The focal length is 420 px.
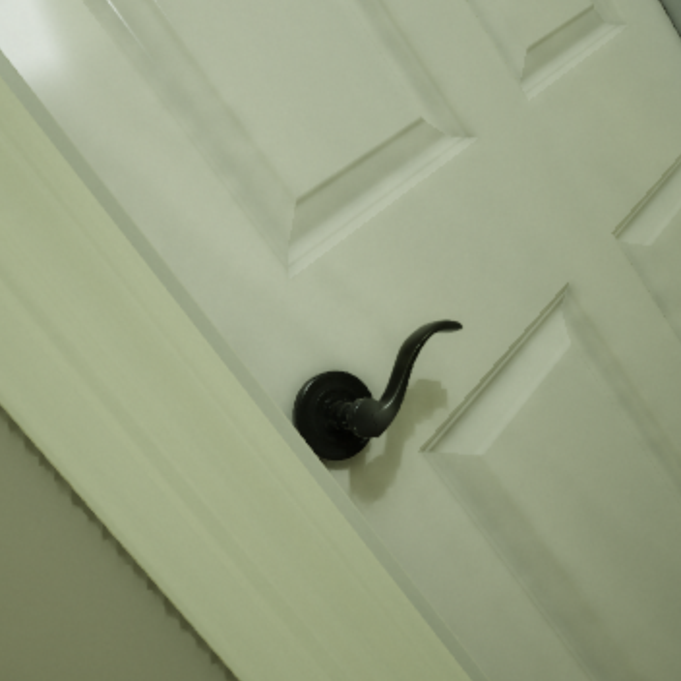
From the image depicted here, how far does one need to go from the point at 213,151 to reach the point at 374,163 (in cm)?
14.0

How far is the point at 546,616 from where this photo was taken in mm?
391

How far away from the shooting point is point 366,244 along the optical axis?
1.144 feet

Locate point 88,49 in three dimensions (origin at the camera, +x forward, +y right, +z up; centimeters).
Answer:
(26.7, -17.5, 20.1)

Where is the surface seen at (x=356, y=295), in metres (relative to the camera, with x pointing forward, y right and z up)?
(0.339, 0.011, 0.037)

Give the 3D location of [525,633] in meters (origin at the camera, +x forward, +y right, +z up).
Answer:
(0.372, 0.150, -0.243)

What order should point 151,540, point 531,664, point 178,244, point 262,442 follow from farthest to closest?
1. point 531,664
2. point 178,244
3. point 262,442
4. point 151,540

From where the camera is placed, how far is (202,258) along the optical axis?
0.29 meters

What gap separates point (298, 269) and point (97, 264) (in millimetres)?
192

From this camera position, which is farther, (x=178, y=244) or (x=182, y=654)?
(x=178, y=244)

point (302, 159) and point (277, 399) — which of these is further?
point (302, 159)

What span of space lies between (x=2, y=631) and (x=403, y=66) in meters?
0.48

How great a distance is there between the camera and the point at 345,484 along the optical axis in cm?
31.5

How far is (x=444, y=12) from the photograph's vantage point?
1.385 feet

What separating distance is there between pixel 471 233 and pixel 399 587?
1.033 ft

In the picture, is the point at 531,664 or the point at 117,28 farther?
the point at 531,664

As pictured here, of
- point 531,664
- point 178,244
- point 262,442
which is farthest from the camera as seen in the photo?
point 531,664

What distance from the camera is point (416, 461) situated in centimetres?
34.5

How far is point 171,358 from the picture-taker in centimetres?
14.4

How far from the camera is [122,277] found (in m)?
0.14

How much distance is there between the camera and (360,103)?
36.4 centimetres

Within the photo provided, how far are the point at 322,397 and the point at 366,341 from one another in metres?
0.06

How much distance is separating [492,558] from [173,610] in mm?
301
